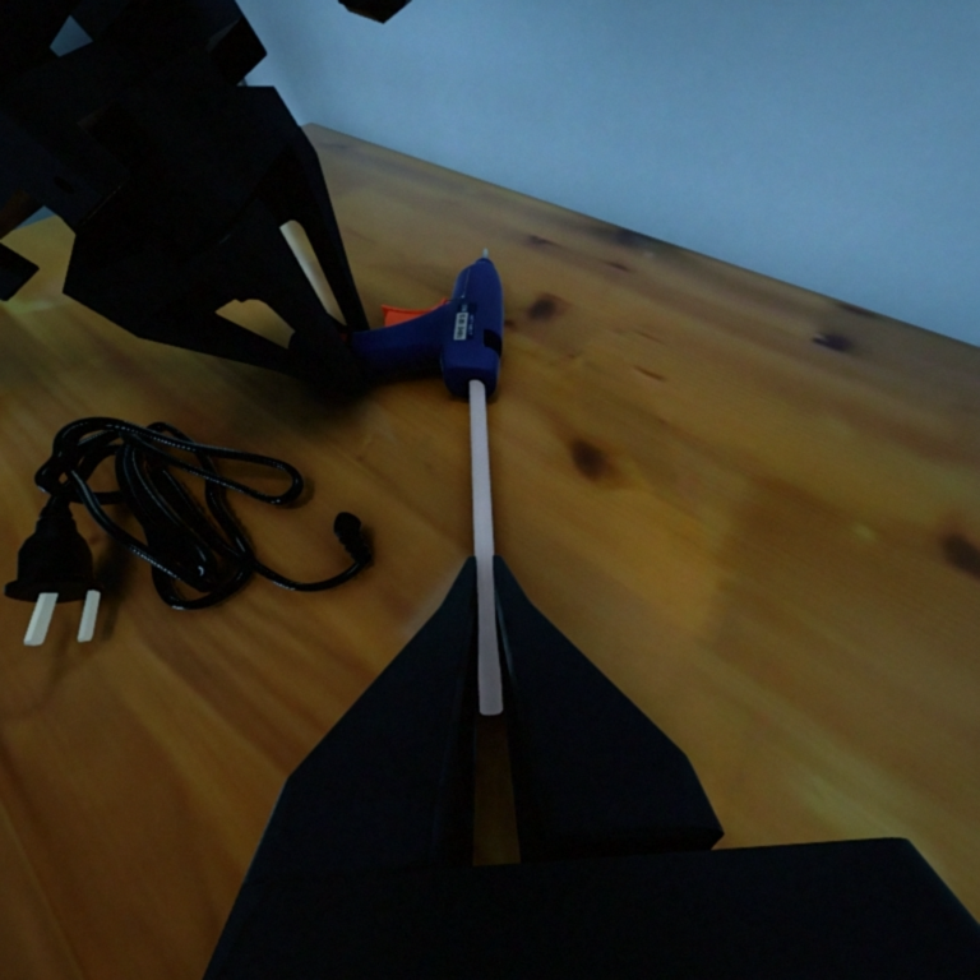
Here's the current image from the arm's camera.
Operator: Could you estimate how far the blue glue gun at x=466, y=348 is from the fingertips of the gripper?
Robot: 102 millimeters
